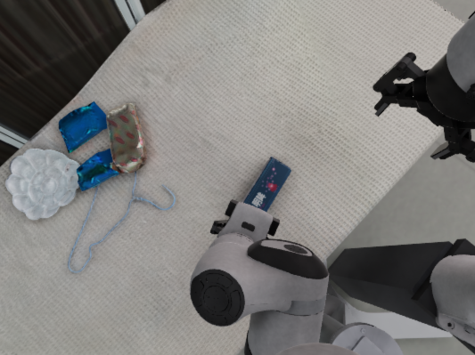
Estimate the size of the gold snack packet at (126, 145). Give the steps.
True span ≈ 16.9 cm
Edges: (124, 104), (129, 173)
Span in pixels = √((129 - 124)² + (173 - 104)²) = 69 px
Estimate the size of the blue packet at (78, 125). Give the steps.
True span ≈ 11.5 cm
Edges: (62, 137), (102, 110)
Span in pixels = √((102 - 62)² + (137 - 110)²) = 48 px
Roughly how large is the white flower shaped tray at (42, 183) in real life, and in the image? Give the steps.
True span ≈ 17.5 cm
Edges: (5, 182), (79, 186)
Span in pixels = √((79 - 5)² + (186 - 182)²) = 74 px
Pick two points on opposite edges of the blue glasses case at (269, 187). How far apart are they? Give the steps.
True span ≈ 5.6 cm
Edges: (256, 178), (277, 192)
Span in pixels = √((277 - 256)² + (192 - 178)²) = 25 px
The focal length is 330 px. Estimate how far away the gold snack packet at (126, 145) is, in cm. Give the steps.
Distance from the camera = focal length × true span / span in pixels = 330 × 16.9 / 69 = 80.8 cm
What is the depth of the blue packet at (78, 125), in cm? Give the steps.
Distance from the camera = focal length × true span / span in pixels = 330 × 11.5 / 48 = 79.1 cm
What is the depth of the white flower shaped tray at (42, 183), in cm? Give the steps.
Distance from the camera = focal length × true span / span in pixels = 330 × 17.5 / 74 = 78.0 cm
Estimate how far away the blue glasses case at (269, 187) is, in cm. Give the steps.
Distance from the camera = focal length × true span / span in pixels = 330 × 5.6 / 25 = 73.9 cm
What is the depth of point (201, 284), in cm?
39.2
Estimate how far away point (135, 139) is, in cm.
76.4
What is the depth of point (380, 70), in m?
0.821
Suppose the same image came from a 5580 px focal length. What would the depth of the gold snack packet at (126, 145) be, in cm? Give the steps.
Distance from the camera = focal length × true span / span in pixels = 5580 × 16.9 / 69 = 1366.7 cm
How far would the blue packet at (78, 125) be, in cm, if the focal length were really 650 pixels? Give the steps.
Distance from the camera = focal length × true span / span in pixels = 650 × 11.5 / 48 = 155.7 cm
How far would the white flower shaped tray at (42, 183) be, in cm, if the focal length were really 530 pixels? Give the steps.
Distance from the camera = focal length × true span / span in pixels = 530 × 17.5 / 74 = 125.3 cm
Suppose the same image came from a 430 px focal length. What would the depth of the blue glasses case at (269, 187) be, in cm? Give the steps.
Distance from the camera = focal length × true span / span in pixels = 430 × 5.6 / 25 = 96.3 cm
